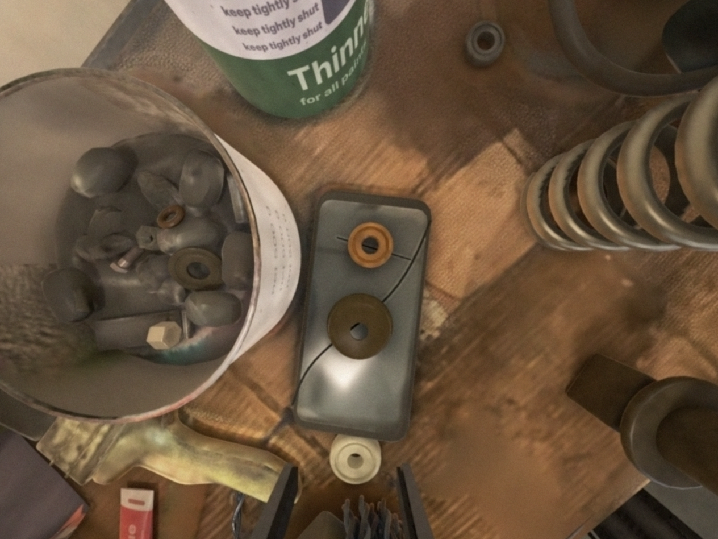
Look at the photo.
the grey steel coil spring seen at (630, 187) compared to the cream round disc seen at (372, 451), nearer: the grey steel coil spring
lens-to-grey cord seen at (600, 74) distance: 11cm
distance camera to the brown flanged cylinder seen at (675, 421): 12cm
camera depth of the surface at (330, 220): 16cm
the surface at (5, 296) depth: 13cm
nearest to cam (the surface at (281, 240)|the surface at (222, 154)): the surface at (222, 154)
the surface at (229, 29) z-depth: 10cm
